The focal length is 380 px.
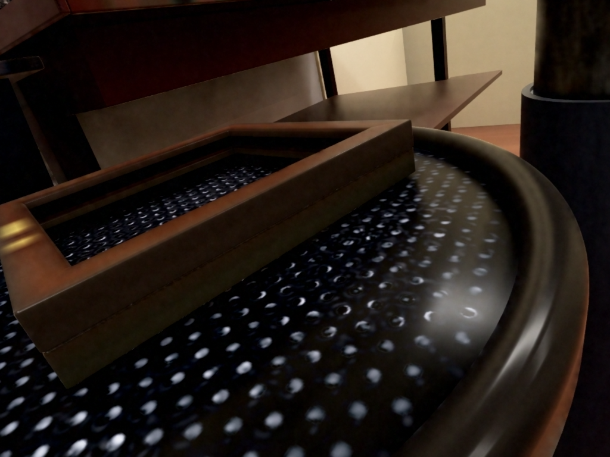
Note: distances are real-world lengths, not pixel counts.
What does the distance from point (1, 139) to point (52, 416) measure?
1.069ft

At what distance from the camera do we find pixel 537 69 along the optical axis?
343mm

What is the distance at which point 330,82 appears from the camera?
208.6 cm

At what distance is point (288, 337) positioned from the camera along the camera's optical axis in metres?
0.12

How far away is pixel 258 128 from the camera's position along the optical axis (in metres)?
0.27

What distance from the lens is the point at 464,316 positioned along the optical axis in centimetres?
10.8

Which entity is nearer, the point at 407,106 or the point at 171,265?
the point at 171,265

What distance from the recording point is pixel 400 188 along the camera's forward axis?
0.651 feet

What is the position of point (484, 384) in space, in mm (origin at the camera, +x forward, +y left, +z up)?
(73, -35, -30)

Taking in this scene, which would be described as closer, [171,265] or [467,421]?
[467,421]

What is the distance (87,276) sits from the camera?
0.11 m

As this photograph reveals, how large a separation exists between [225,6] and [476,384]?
0.54 m

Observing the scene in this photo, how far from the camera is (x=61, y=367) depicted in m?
0.11

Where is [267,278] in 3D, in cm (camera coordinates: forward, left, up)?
(15.1, 1.5, -2.0)

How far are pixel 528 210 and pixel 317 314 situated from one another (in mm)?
82

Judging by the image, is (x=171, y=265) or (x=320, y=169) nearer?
(x=171, y=265)

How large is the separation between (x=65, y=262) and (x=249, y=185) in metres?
0.07

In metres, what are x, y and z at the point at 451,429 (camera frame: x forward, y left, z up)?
(0.067, -0.026, -0.036)

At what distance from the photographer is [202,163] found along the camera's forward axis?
0.961 ft

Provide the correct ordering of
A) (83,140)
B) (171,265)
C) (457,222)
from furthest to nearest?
(83,140), (457,222), (171,265)

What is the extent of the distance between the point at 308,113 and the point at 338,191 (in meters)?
1.65

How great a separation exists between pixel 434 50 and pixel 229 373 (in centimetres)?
191.8

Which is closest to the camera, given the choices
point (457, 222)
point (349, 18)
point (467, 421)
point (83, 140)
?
point (467, 421)
